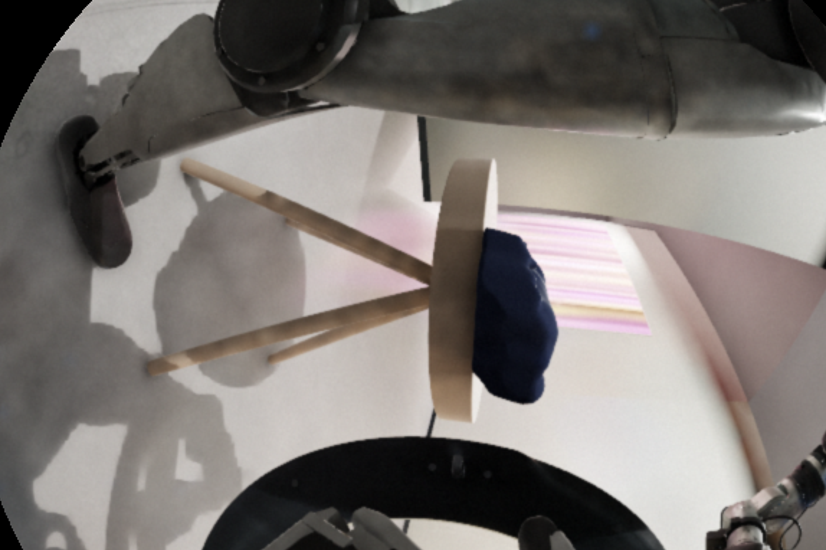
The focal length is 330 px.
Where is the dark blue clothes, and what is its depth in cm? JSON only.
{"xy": [523, 340], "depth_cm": 23.0}
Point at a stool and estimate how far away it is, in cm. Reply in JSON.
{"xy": [442, 301], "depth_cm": 27.0}
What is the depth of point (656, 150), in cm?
129.8
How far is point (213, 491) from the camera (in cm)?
46.1
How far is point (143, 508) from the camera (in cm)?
29.6
